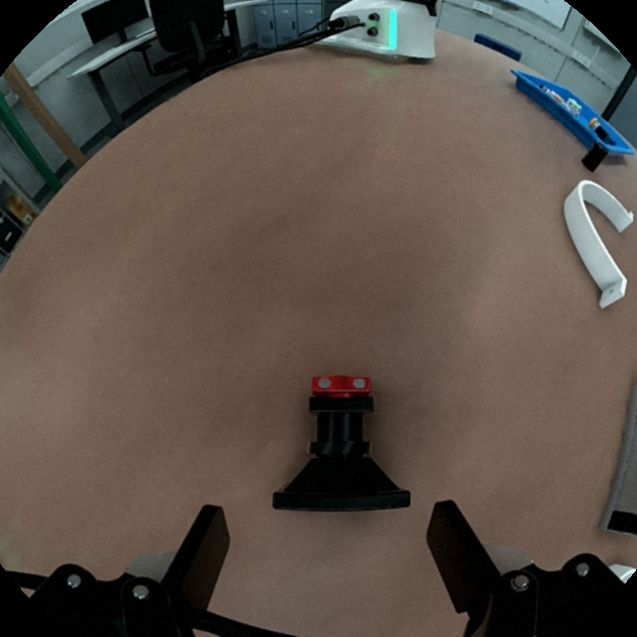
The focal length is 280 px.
range to the white curved band @ (615, 210): 17.9 cm.
real distance the white curved band @ (615, 210) to the surface at (353, 439): 40.2 cm.
the surface at (372, 560) camera range: 10.4 cm.
the surface at (95, 457) distance from viewpoint: 12.0 cm.
Distance (the surface at (95, 457), the surface at (403, 521)): 18.7 cm.
